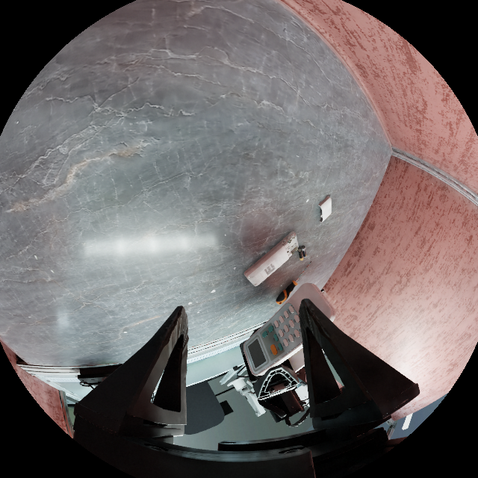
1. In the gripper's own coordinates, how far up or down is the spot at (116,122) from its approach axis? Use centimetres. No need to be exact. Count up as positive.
12
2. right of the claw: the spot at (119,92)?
nope
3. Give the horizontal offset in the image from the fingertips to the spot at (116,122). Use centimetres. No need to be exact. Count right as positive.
-11
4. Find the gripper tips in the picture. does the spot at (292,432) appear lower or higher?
lower
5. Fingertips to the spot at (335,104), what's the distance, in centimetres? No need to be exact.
33
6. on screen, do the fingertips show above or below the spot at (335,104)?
below
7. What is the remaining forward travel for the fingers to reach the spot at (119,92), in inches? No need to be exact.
3
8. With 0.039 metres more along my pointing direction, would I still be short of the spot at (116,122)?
yep
